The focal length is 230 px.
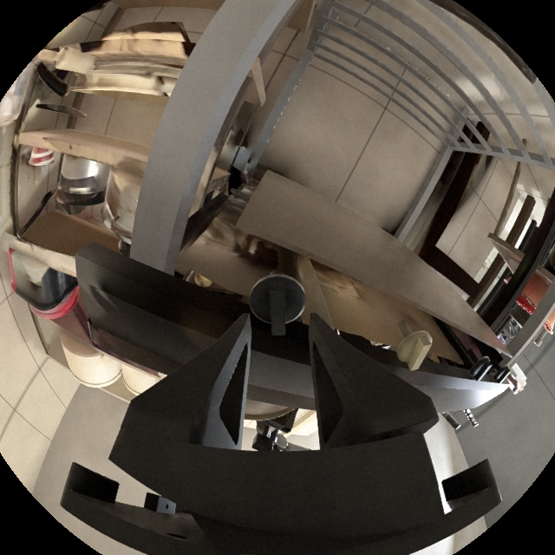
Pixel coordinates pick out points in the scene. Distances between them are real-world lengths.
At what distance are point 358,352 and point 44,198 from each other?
847 mm

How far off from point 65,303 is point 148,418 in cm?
105.9

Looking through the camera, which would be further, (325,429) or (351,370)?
(325,429)

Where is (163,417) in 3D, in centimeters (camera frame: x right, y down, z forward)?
(-2.5, 3.1, 3.8)

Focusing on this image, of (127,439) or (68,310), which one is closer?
(127,439)

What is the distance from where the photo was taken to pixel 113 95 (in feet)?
1.522

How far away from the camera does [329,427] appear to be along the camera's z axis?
3.15 inches

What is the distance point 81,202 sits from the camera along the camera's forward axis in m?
0.460

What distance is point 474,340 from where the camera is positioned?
0.375 metres

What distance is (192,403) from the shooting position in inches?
1.75

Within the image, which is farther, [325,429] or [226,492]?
[325,429]

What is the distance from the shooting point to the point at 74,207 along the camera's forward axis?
20.04 inches

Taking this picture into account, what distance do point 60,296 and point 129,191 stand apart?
60.7cm

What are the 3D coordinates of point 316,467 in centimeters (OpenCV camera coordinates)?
(0.7, 3.6, 3.2)

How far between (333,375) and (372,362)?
0.045ft

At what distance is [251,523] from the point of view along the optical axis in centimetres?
2.3

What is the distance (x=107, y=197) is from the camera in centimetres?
43.8
